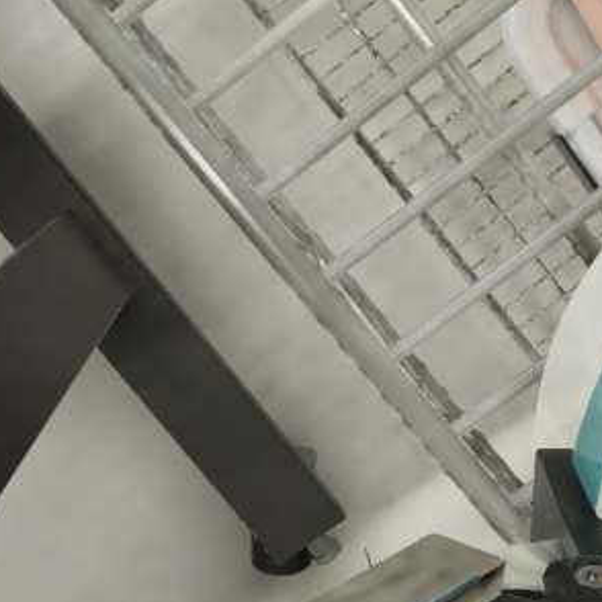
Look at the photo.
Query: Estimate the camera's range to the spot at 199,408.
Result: 0.892 m
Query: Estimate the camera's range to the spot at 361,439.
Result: 0.976 m
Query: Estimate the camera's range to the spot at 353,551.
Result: 1.005 m
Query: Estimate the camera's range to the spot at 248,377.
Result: 0.962 m
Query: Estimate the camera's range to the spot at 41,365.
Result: 0.631 m
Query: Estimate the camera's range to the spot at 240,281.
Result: 0.939 m
